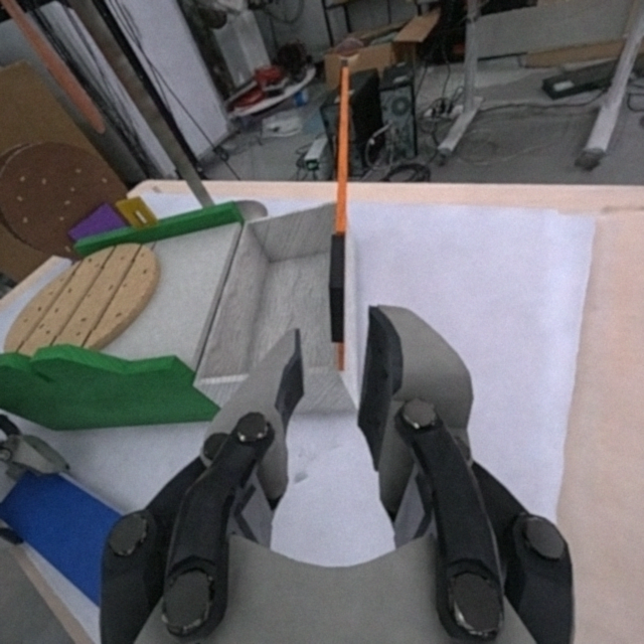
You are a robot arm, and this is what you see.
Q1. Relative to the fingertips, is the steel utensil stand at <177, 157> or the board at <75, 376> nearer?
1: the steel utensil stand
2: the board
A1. 2

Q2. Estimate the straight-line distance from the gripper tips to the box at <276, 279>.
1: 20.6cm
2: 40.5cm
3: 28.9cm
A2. 3

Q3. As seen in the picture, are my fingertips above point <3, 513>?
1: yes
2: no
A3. 1

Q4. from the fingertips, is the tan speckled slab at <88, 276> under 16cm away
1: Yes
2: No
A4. 2

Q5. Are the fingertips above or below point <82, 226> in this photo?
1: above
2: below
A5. 2

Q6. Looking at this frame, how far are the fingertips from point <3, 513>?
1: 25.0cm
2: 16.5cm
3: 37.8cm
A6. 3

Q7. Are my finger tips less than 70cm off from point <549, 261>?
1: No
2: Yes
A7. 2

